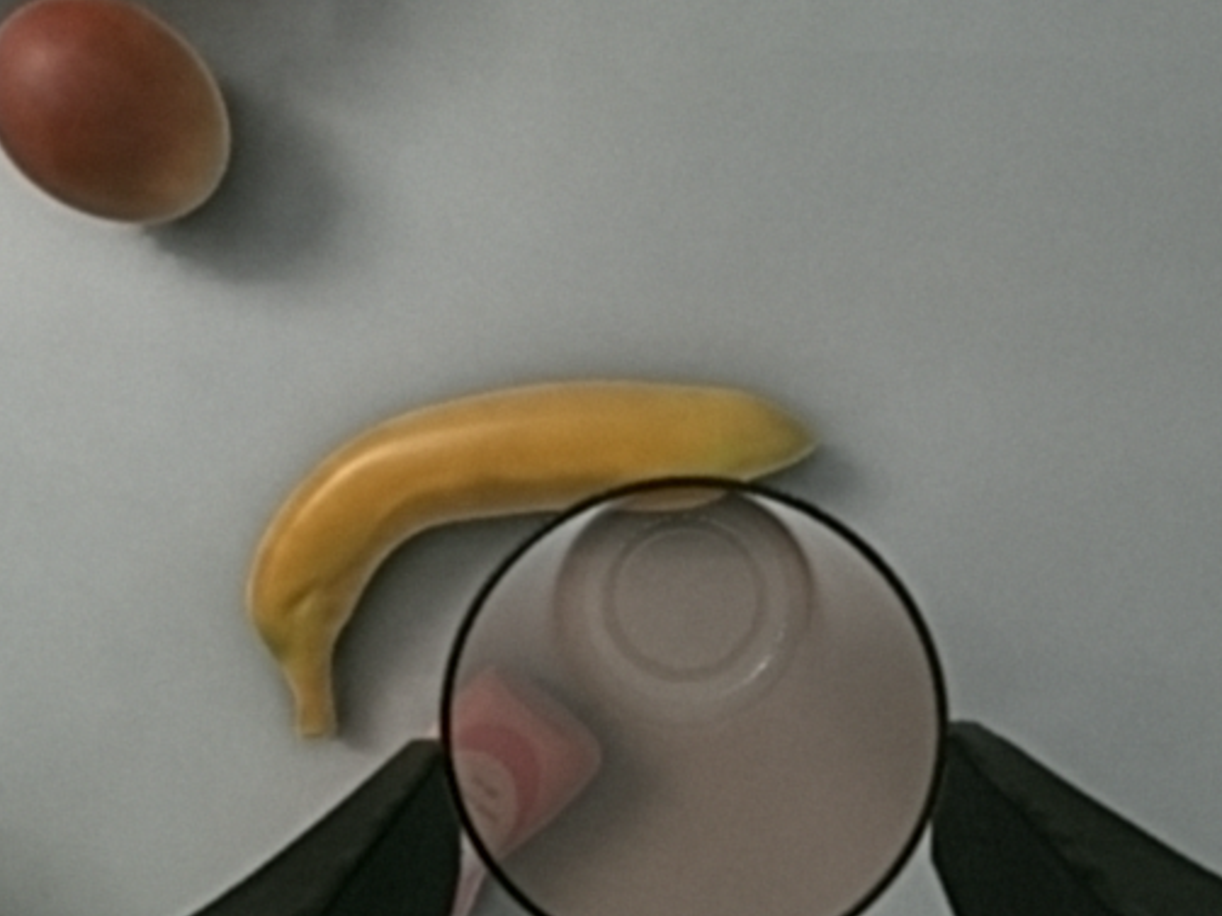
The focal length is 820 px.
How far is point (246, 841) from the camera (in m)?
0.280
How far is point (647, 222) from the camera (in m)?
0.274
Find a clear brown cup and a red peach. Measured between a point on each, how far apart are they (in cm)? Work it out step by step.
Clear brown cup: pixel (618, 713), depth ≈ 19.9 cm
Red peach: pixel (139, 115), depth ≈ 23.3 cm
Difference across the image ≈ 21.3 cm
Depth difference = 23.3 - 19.9 = 3.4 cm
Total distance = √(difference across the image² + depth difference²) = √(21.3² + 3.4²) = 21.6 cm
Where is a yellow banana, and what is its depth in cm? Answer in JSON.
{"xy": [438, 443], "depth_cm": 23.8}
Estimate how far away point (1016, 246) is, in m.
0.266
